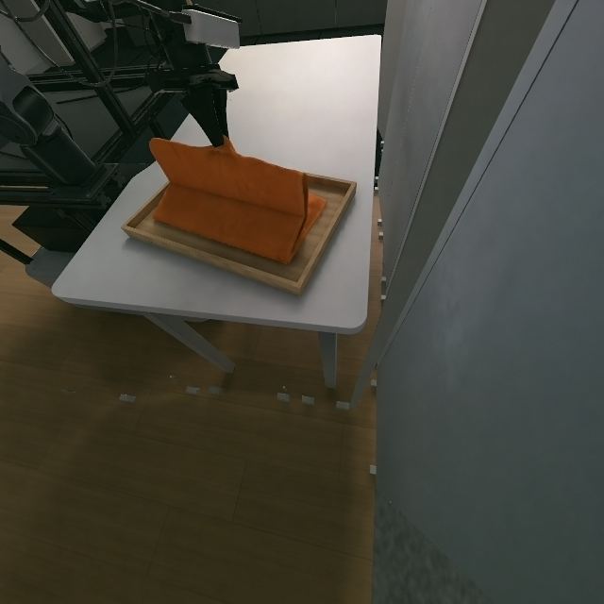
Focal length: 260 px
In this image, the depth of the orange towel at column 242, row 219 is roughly 47.8 cm.
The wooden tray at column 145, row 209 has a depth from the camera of 55.6 cm.
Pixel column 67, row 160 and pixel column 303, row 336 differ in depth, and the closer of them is pixel column 67, row 160.
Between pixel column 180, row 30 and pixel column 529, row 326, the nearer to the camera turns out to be pixel column 529, row 326.
